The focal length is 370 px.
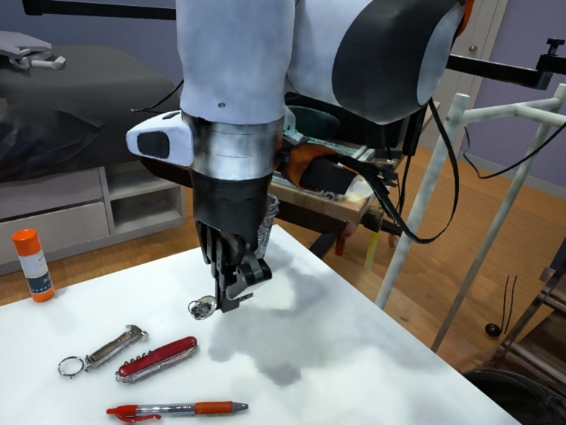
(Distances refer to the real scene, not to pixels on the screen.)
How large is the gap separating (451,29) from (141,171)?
1978 mm

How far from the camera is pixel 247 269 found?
337 millimetres

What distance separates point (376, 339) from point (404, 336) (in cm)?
4.3

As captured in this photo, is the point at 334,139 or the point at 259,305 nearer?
the point at 259,305

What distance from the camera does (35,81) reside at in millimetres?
1519

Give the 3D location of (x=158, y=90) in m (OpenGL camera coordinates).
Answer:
(-0.578, 0.568, -1.701)

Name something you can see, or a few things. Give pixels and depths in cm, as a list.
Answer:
- hammer keychain [106,353]: 42.6 cm
- glue stick [36,264]: 47.6 cm
- black key fob [202,310]: 39.7 cm
- mesh basket [275,211]: 55.2 cm
- pen [196,409]: 37.9 cm

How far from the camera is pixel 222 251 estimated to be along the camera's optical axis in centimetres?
35.7

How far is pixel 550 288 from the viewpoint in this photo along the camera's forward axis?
1253mm

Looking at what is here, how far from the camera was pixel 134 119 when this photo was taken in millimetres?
1643

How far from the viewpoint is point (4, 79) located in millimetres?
1489

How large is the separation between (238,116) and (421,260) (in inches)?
73.48

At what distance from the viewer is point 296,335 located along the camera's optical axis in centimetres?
48.8

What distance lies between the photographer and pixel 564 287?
1787 mm

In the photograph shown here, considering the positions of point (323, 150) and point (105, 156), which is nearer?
point (323, 150)

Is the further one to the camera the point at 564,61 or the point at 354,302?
the point at 564,61

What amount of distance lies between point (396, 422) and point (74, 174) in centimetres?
164.2

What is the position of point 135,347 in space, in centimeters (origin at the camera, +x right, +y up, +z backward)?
(-18.2, -16.6, -45.2)
